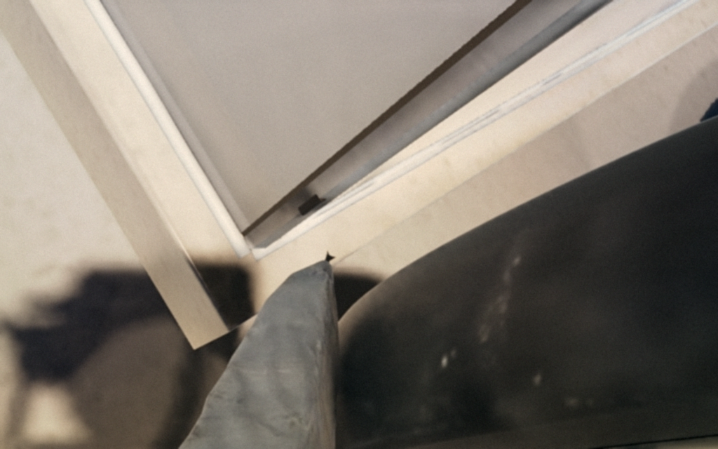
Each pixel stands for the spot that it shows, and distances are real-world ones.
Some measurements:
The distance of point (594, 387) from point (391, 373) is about 3 cm.
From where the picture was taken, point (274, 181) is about 19 cm away.
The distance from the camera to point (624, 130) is 36 cm.
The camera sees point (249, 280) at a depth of 22 cm.
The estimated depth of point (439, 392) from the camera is 9 cm.
